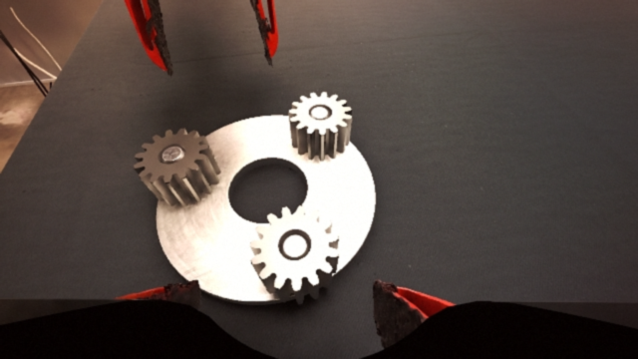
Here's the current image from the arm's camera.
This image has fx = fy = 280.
1. Please tell me the depth of point (374,168) as seen from the camera. Measure in mm. Tell me briefly.
I'd say 200 millimetres.
2. does the metal planetary gear located at (300,272) exceed 310 millimetres in distance from the camera
no
3. Given point (260,217) and point (160,344), return the one closer to the camera. Tell me briefly.
It's point (160,344).
4. Depth of point (51,102) from the viewer? Measure in mm. Tell me briefly.
Depth: 240 millimetres.
5. At what distance from the camera does point (272,283) appear? Measure in mm. Tell me briefly.
132 millimetres from the camera.
6. Estimate, in the real 3D scene, the distance from point (407,180) to point (310,238). Measure in mm. Tell me briefly.
That's roughly 93 millimetres.
7. Give me the range from the camera to point (310,238). Measure in mm. Tell me briefly.
Depth: 133 millimetres.
8. Could you tell me how far apart point (160,344) and the metal planetary gear located at (300,272) really are? Measure in mm. Tell me briefly.
Close to 113 millimetres.
